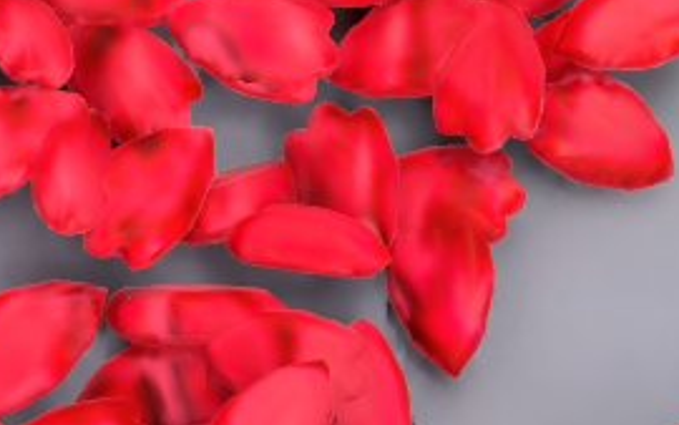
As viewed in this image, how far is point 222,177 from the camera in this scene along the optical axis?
49.7cm

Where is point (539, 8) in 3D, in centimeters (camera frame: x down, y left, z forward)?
(-2.4, -2.4, 50.5)

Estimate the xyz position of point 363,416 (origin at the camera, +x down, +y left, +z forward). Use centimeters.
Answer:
(2.3, -0.3, 48.9)

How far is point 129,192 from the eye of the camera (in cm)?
48.6

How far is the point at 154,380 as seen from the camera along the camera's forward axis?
0.49 metres

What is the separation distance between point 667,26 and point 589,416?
46 millimetres

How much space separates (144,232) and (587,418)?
5.7 cm

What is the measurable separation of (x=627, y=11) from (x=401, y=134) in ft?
0.10

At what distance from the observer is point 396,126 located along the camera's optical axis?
0.51m

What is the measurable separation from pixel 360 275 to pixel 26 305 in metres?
0.04

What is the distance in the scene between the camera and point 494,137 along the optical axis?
0.49 m

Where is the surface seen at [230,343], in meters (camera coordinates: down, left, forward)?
(0.015, 0.013, 0.489)

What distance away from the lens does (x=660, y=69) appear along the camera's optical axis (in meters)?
0.51

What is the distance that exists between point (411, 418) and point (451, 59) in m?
0.04

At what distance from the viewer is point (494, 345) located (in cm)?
50.1

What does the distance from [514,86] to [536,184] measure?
0.02 meters

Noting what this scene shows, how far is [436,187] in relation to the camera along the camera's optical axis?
49.7 cm

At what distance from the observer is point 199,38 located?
1.625ft
